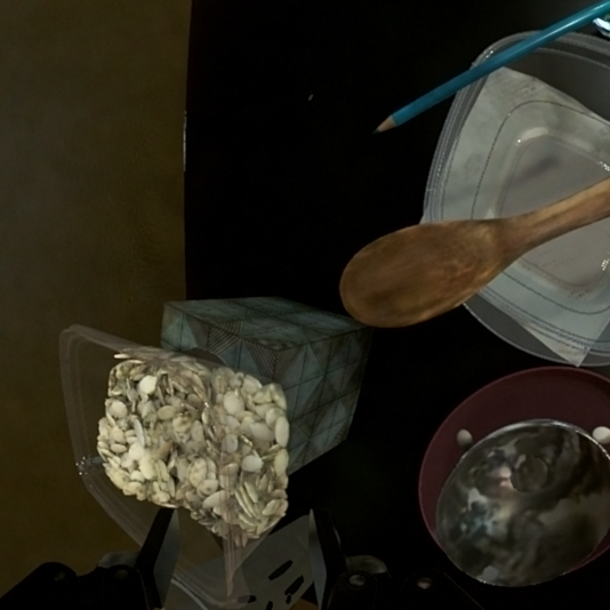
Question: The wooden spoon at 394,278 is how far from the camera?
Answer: around 7.2 inches

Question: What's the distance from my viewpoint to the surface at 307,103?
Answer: around 12.5 inches

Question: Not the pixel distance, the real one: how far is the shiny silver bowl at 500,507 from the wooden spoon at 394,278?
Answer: around 8.1 inches

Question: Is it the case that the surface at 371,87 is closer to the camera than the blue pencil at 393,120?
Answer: no

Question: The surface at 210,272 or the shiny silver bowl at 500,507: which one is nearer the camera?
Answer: the shiny silver bowl at 500,507

